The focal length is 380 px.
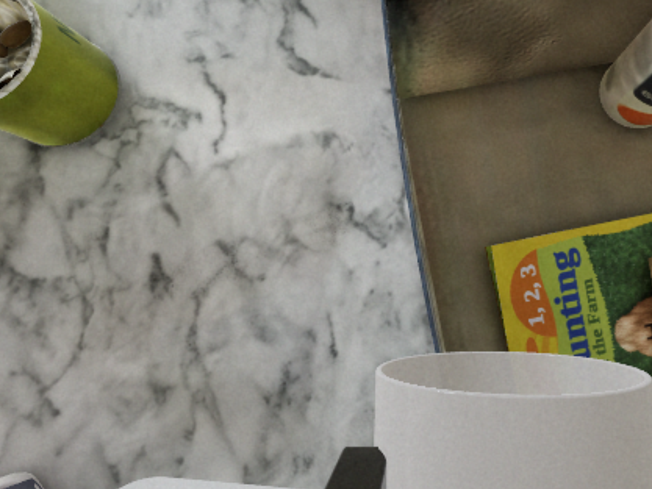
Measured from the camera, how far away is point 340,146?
280mm

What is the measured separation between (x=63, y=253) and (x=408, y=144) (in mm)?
253

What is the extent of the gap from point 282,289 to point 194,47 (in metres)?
0.194

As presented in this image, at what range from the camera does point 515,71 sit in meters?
0.238

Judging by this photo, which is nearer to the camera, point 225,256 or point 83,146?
point 225,256

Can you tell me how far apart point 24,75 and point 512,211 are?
0.303 metres

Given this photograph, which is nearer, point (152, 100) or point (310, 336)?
point (310, 336)

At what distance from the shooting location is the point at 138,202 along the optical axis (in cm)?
31.4

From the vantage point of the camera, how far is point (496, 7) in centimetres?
18.3

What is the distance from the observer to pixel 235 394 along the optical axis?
28.1 cm

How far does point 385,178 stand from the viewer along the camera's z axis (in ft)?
0.882

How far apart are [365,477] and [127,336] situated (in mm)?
288

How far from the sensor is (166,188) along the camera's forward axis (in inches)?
12.20

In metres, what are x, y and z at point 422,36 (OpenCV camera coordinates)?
(0.058, -0.118, 0.205)

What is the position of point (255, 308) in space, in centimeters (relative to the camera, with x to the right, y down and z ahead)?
(-4.0, 4.4, 28.4)

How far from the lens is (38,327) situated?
0.322m

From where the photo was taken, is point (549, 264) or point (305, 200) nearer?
point (549, 264)
